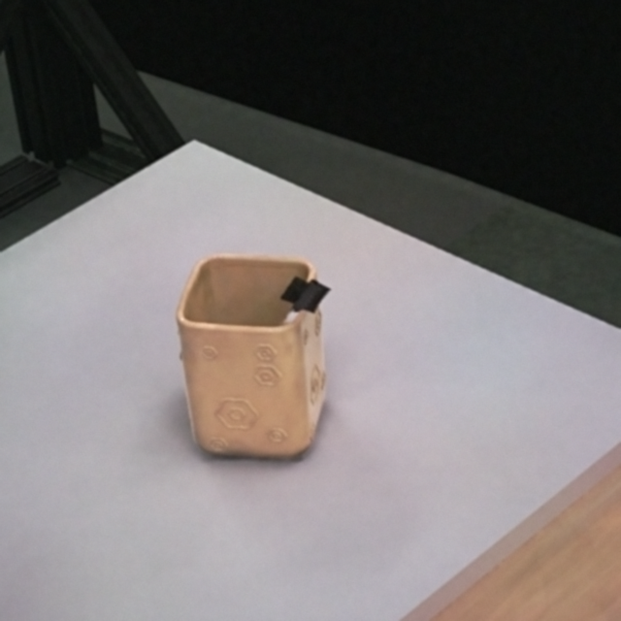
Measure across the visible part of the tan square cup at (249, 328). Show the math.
Actual size ≈ 13.2 cm
Endpoints: (244, 254), (258, 456)
Size in the image = √((258 − 244)² + (456 − 254)²) = 202 px
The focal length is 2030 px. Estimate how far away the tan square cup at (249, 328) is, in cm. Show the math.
Distance from the camera = focal length × actual size ÷ size in the image = 2030 × 13.2 ÷ 202 = 132.7 cm
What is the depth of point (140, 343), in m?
1.443
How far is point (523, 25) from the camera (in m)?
2.629
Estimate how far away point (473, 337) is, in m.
1.418
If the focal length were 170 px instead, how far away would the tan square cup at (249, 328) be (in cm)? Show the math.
Distance from the camera = focal length × actual size ÷ size in the image = 170 × 13.2 ÷ 202 = 11.1 cm
